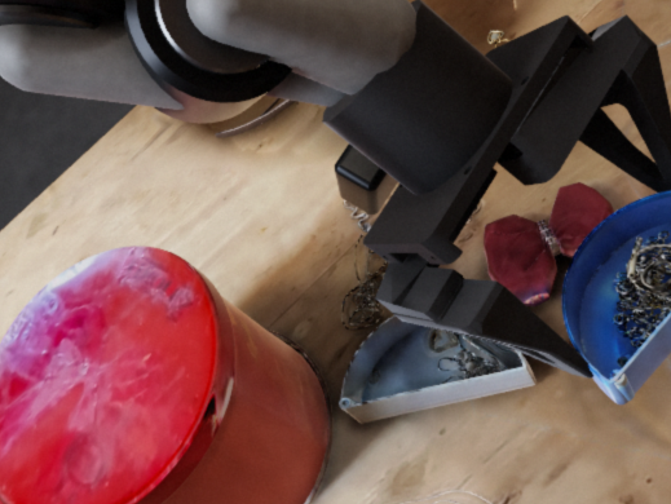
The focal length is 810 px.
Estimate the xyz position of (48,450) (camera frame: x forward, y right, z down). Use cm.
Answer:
(36.8, -12.8, 8.9)

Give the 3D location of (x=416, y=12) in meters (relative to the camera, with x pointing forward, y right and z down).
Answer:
(0.282, 0.028, -0.083)

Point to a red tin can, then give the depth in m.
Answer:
(246, 481), 0.381 m

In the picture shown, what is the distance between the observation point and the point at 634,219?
1.151 ft

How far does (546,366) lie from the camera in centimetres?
41.1

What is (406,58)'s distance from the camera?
0.900 ft

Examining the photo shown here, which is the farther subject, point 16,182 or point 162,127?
point 16,182

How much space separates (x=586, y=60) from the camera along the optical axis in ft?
0.970

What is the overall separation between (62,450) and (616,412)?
0.257 metres

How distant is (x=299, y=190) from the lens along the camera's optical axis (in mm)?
532

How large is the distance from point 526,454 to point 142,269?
0.207 meters

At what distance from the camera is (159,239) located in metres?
0.564

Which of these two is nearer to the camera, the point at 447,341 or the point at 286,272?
the point at 447,341

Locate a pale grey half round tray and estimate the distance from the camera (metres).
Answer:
(416, 376), 0.435 metres

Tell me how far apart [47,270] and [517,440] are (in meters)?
0.366

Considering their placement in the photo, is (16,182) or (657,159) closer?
(657,159)

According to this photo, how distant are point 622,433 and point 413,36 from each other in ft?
0.723

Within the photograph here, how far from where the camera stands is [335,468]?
0.434 m

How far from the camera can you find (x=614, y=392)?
0.319 metres
